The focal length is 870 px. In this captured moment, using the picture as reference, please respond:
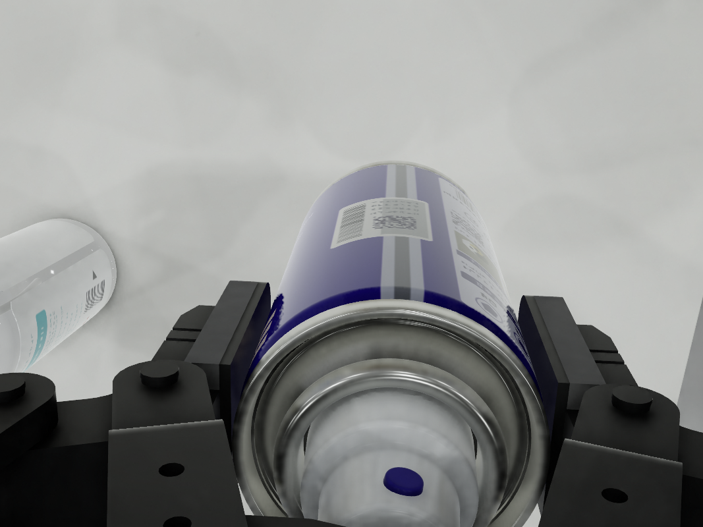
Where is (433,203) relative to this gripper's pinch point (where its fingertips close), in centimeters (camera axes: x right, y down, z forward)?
(0.8, -2.7, 1.2)

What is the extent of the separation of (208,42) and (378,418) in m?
0.225

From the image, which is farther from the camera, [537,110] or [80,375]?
[80,375]

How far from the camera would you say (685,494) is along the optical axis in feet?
0.348

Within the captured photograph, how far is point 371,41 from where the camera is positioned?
30.1cm

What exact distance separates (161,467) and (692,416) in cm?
93.8

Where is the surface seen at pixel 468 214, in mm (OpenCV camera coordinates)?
(23, -10, 175)

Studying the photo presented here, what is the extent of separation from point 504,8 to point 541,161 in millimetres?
54

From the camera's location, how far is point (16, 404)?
107mm

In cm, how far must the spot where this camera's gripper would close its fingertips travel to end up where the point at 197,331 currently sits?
3.5

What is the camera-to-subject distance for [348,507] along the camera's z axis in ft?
0.321

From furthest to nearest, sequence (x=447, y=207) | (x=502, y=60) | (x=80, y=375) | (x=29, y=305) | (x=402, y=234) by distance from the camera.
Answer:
(x=80, y=375) > (x=502, y=60) > (x=29, y=305) > (x=447, y=207) > (x=402, y=234)

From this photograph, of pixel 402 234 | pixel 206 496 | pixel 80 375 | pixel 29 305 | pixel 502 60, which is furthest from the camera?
pixel 80 375

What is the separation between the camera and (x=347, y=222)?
0.155 meters

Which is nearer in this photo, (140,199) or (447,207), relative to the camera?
(447,207)

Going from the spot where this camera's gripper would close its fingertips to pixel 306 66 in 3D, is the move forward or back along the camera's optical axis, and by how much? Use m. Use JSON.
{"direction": "forward", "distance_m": 0.150}

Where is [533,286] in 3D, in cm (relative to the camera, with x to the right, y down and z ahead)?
(6.6, 0.8, 31.7)

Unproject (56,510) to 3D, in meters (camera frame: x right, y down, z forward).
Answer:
(-0.037, 0.031, 0.110)

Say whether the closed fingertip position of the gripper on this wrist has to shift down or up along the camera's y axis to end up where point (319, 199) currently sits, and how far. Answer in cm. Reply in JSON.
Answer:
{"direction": "up", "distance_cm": 2.9}

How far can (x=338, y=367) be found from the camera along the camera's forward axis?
117 mm

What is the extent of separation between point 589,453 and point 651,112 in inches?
9.33

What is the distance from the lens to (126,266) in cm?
32.3

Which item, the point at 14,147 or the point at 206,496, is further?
the point at 14,147

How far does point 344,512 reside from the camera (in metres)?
0.097

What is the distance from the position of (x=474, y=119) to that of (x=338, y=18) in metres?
0.058

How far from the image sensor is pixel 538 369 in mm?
134
